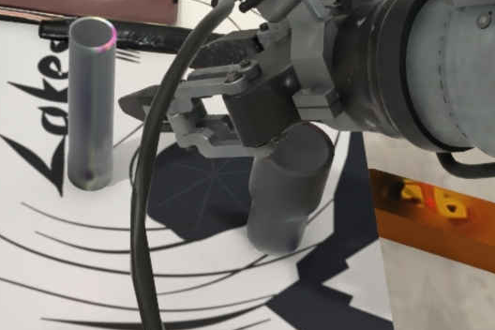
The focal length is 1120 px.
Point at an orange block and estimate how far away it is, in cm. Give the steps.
Position in the image: (479, 241)
Edges: (431, 253), (450, 190)
Size in pixels = √((450 − 431)² + (253 − 190)²) = 66 px
Physical size ≈ 6.3 cm
Distance from the camera = focal length × physical size / size in pixels = 1120 × 6.3 / 66 = 106.9 cm
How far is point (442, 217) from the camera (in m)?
1.057
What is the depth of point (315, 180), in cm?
61.6
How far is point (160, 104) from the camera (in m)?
0.347
